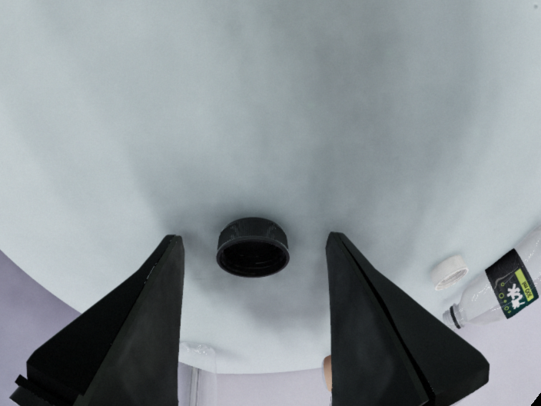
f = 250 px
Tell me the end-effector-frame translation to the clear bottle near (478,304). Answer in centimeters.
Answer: right by 22.0 cm; down by 9.6 cm; forward by 1.6 cm
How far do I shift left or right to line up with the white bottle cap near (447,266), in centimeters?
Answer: right by 13.5 cm
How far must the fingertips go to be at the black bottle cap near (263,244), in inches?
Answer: 0.4 in
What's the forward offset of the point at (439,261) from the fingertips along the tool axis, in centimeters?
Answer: 2.4 cm
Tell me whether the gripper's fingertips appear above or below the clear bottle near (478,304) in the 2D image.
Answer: above
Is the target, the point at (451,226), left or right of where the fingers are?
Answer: right
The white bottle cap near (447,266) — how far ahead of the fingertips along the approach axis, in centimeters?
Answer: 1.6 cm
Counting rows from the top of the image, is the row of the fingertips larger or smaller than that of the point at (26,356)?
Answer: smaller
